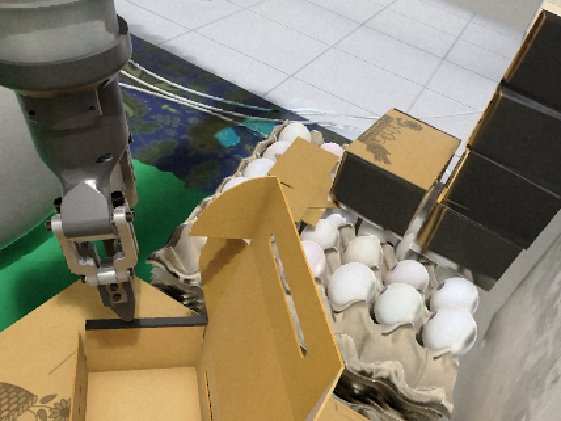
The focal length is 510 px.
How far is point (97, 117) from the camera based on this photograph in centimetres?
25.3

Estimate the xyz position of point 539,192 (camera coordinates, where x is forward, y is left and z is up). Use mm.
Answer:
(439, -222, 16)

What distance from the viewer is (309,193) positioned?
545 mm

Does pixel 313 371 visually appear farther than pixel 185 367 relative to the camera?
No

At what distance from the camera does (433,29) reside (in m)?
1.984

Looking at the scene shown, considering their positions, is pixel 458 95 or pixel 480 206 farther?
pixel 458 95

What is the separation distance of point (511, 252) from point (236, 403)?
29.6 centimetres

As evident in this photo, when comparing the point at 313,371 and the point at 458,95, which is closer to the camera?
the point at 313,371

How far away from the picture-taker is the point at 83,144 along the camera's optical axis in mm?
260

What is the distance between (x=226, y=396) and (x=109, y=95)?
20.8 centimetres

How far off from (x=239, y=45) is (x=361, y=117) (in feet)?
1.347

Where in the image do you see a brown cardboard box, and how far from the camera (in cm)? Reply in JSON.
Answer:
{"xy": [266, 390], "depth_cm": 29.2}

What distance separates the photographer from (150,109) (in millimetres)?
1042

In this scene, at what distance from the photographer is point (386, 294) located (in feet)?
1.569

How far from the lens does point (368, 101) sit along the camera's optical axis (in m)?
1.348

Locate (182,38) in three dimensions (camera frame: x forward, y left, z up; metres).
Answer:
(1.355, 0.253, 0.445)

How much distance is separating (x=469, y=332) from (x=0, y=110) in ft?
1.681

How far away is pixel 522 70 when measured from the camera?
1.322ft
